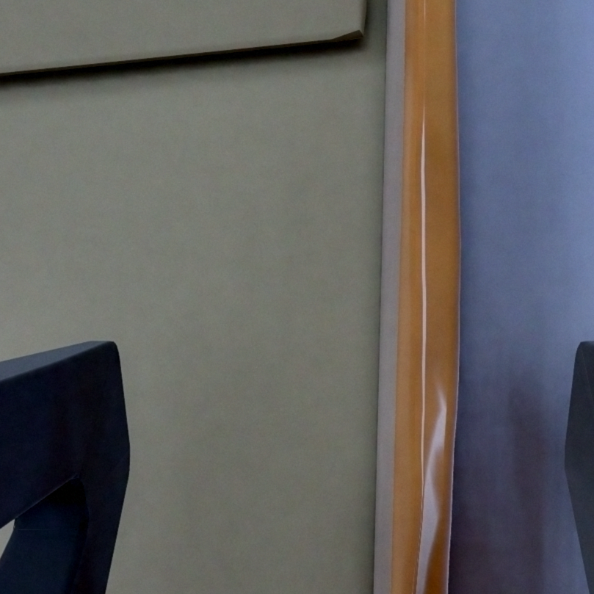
Question: Is the separation between the spot at (468,132) and the camera under 23 centimetres? Format: JSON
Answer: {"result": true}

Question: Is the spot at (480,192) out past 9 centimetres from the camera? Format: JSON
Answer: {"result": true}

Question: Say the depth of the spot at (193,581). Answer in cm. Format: JSON
Answer: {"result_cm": 13.0}

Question: Estimate how far from the lens the spot at (188,247) is. Answer in cm. Format: JSON
Answer: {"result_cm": 14.2}

Question: What's the distance to the spot at (182,579) from the camera position (cm)? Format: JSON
Answer: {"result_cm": 13.1}

Question: distance from camera to the spot at (314,498) (cm)? Format: JSON
Answer: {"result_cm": 12.8}

Question: Estimate the camera's range to the spot at (471,5). Answer in cm. Format: JSON
Answer: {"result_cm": 14.1}

Question: Any idea how far the spot at (471,5) is from the spot at (468,132) (cm)? Format: JSON
Answer: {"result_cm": 2.1}

